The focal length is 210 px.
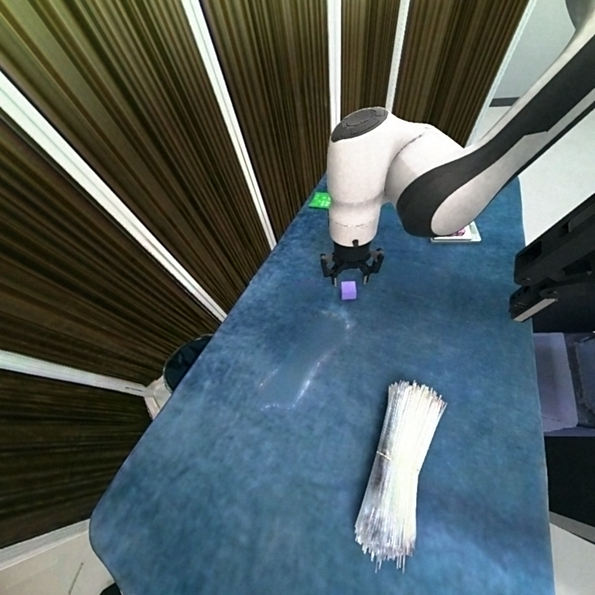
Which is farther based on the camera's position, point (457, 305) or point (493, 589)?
point (457, 305)

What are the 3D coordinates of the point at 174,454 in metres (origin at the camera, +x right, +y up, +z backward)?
(-0.262, -0.335, -0.444)

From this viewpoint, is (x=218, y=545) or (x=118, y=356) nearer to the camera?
(x=218, y=545)

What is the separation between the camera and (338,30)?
775mm

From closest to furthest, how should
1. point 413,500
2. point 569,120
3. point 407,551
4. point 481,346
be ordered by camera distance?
point 569,120 → point 407,551 → point 413,500 → point 481,346

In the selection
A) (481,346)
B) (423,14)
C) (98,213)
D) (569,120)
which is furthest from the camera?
(423,14)

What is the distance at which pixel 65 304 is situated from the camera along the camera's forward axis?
0.634m

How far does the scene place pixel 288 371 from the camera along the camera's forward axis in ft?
1.639

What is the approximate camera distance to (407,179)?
0.263 m

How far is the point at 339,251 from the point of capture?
0.417 meters

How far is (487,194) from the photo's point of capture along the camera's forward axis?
0.760 ft

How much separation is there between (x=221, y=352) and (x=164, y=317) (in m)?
0.506

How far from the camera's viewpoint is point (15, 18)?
372 millimetres

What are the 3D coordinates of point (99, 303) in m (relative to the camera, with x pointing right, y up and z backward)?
(-0.662, -0.019, -0.695)

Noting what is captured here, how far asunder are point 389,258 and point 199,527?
750mm

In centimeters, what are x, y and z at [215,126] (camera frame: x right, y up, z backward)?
(-28.6, 59.8, -72.7)

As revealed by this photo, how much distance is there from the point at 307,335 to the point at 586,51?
520 millimetres

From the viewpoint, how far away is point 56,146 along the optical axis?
45.2 cm

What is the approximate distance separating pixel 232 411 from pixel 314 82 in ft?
4.028

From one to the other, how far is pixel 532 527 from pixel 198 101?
1.221 meters

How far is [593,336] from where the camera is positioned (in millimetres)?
520

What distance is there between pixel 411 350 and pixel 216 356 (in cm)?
48.4

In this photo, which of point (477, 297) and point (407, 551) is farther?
point (477, 297)
